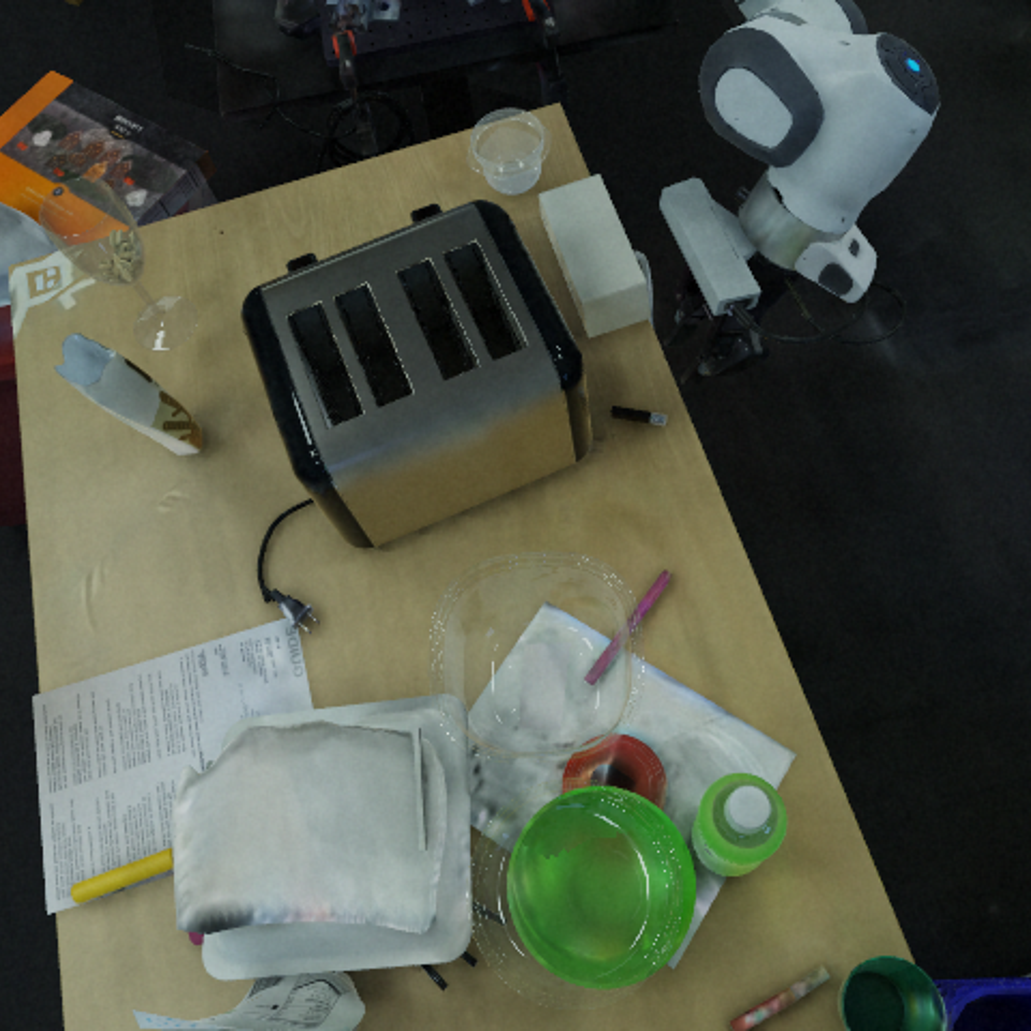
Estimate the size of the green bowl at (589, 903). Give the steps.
Actual size ≈ 17.4 cm
Endpoints: (466, 893), (683, 893)
Size in the image = 683 - 466 = 217 px
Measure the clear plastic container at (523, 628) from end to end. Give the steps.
Actual size ≈ 19.2 cm
Endpoints: (427, 658), (644, 658)
Size in the image = 644 - 427 = 217 px
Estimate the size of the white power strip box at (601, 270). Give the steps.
Actual size ≈ 18.2 cm
Endpoints: (568, 185), (623, 326)
Size in the image = √((623 - 568)² + (326 - 185)²) = 151 px
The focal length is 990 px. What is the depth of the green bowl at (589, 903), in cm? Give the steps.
Depth = focal length · actual size / size in the image = 990 · 17.4 / 217 = 79.4 cm
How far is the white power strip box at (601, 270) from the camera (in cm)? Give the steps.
Depth = focal length · actual size / size in the image = 990 · 18.2 / 151 = 119.3 cm
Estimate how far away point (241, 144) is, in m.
2.32
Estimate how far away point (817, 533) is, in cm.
178.9
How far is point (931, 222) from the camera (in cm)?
204.0
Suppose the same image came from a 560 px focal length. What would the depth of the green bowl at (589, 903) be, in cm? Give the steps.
Depth = focal length · actual size / size in the image = 560 · 17.4 / 217 = 44.9 cm
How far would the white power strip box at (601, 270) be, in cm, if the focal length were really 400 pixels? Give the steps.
Depth = focal length · actual size / size in the image = 400 · 18.2 / 151 = 48.2 cm
